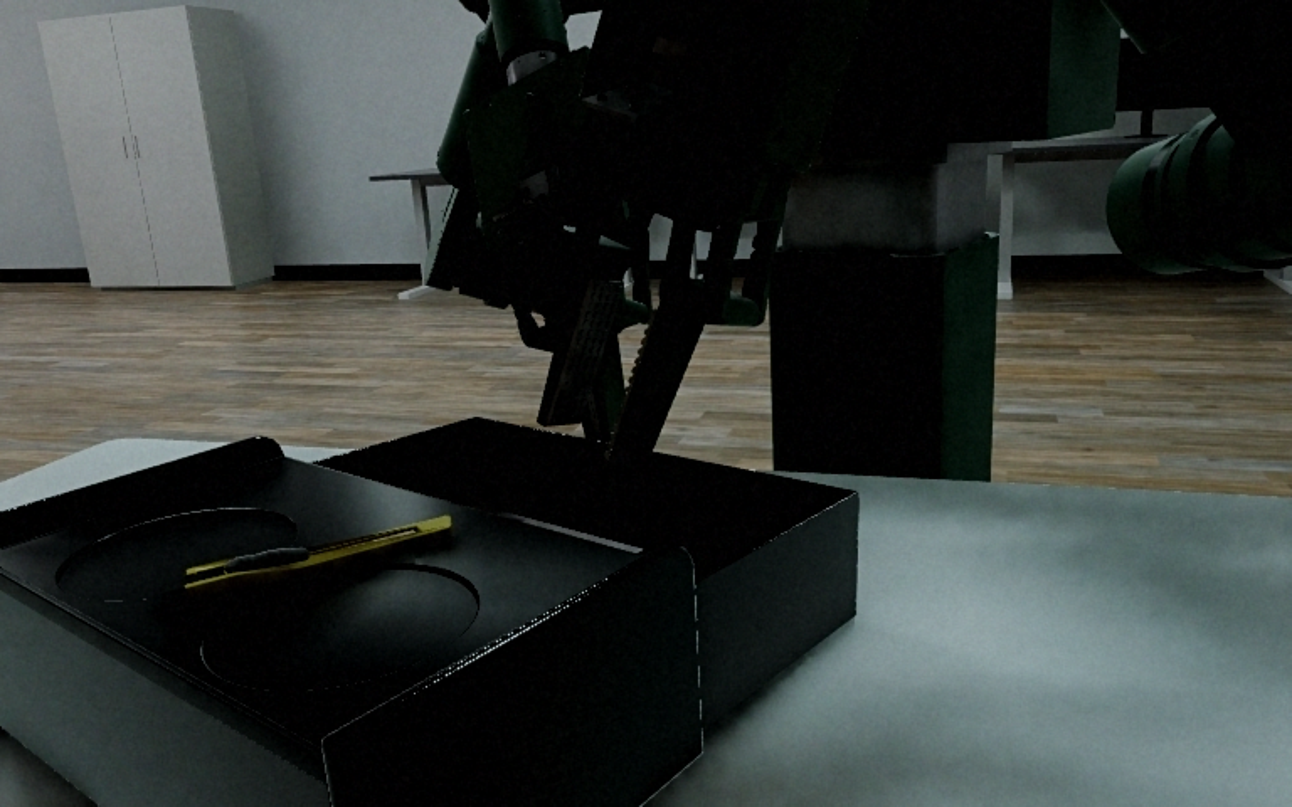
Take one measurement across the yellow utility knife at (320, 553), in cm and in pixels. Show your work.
Real span ~ 9.8 cm
Edges: (165, 596), (450, 519)
Span in pixels = sqrt((450 - 165)**2 + (596 - 519)**2) = 295 px
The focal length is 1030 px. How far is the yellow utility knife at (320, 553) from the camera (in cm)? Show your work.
Distance from the camera = focal length * real span / span in pixels = 1030 * 9.8 / 295 = 34.2 cm
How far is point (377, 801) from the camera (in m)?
0.246
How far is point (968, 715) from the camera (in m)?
0.373
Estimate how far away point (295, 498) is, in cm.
42.9
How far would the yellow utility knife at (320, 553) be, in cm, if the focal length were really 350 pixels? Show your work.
Distance from the camera = focal length * real span / span in pixels = 350 * 9.8 / 295 = 11.6 cm
